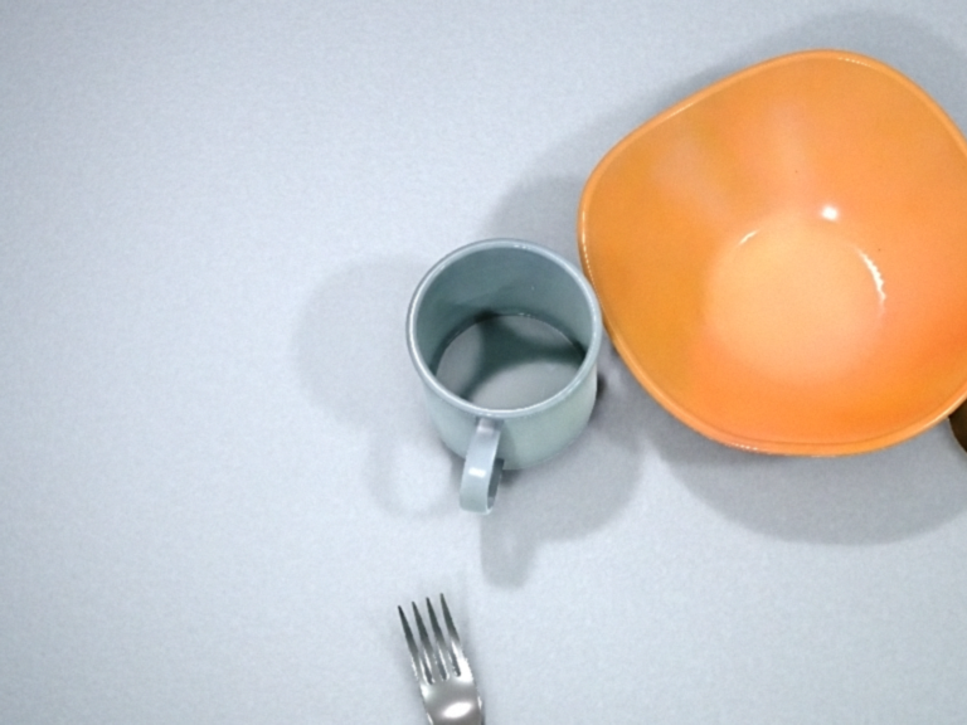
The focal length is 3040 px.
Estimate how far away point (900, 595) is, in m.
1.410
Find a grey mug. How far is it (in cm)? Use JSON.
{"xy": [534, 364], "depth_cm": 144.7}
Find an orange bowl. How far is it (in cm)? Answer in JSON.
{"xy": [894, 292], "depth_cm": 145.6}
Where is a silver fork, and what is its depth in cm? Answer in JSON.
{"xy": [437, 696], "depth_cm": 139.0}
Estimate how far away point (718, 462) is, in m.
1.434
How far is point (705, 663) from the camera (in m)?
1.399
